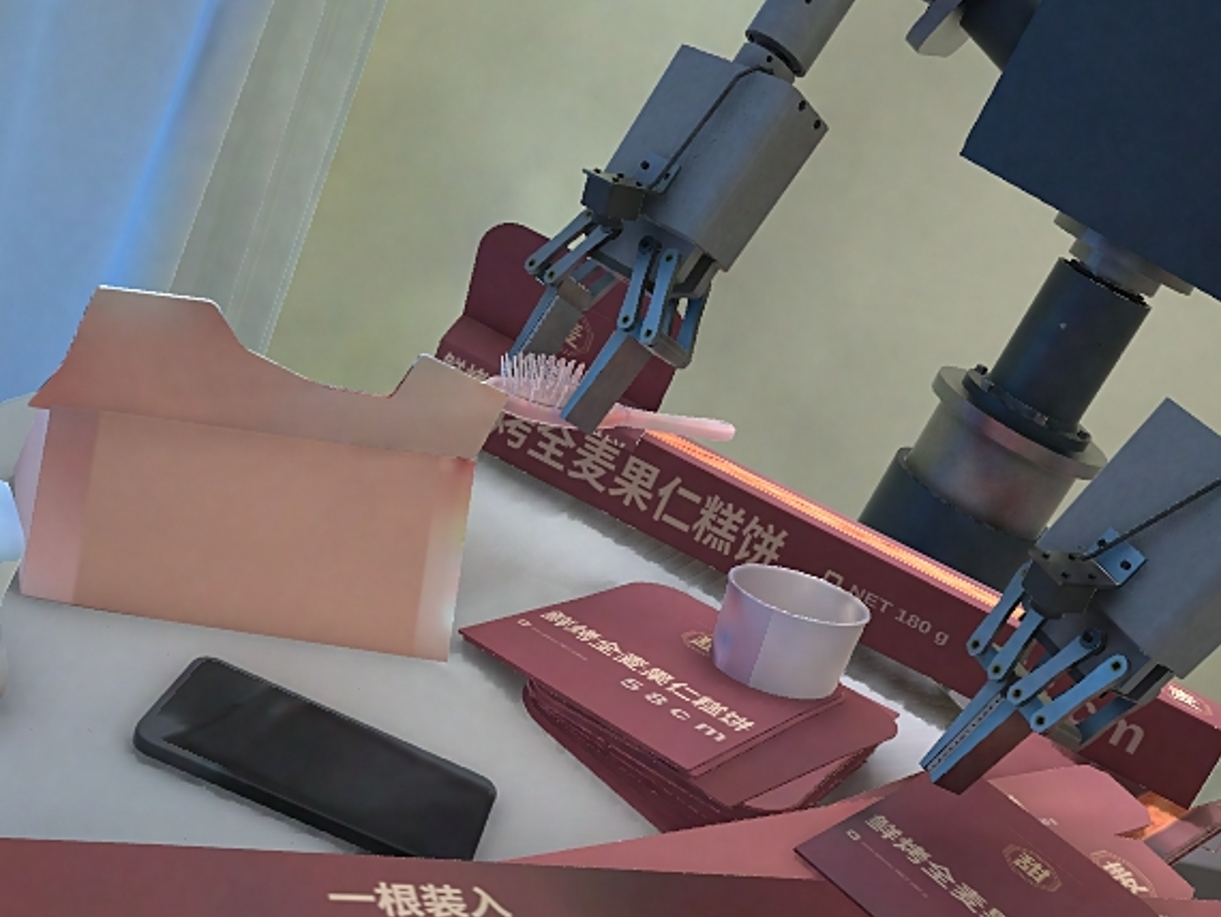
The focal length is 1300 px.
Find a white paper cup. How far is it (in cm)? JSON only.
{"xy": [806, 654], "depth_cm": 73.1}
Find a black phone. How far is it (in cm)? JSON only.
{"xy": [375, 806], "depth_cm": 54.6}
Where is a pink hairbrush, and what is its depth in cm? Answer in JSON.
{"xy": [528, 403], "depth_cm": 70.0}
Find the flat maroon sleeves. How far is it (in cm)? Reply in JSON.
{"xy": [705, 718], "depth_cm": 68.6}
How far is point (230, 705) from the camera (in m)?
0.56
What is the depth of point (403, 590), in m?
0.67
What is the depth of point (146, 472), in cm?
59.5
